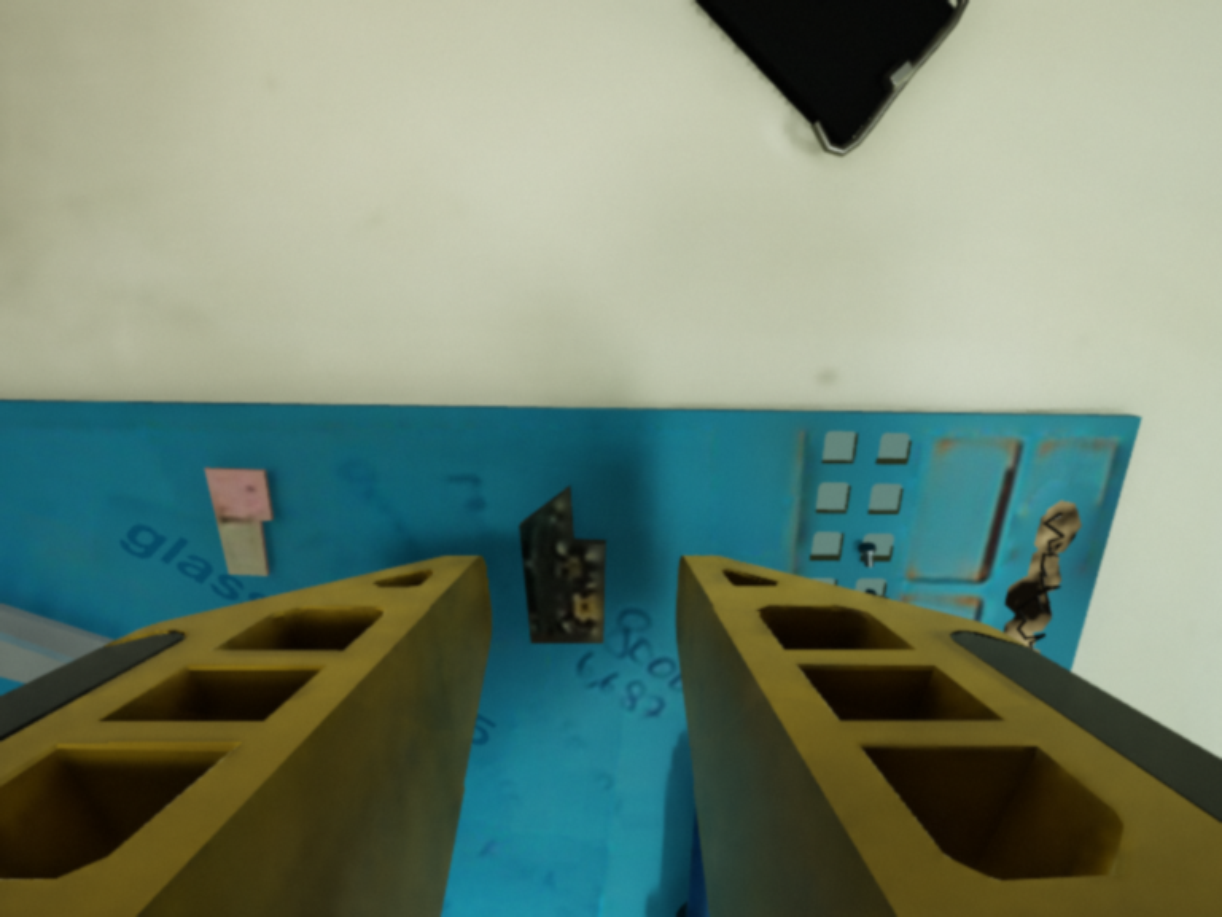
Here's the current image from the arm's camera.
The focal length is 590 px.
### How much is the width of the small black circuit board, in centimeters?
1.3 centimetres

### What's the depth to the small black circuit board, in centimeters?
9.7 centimetres

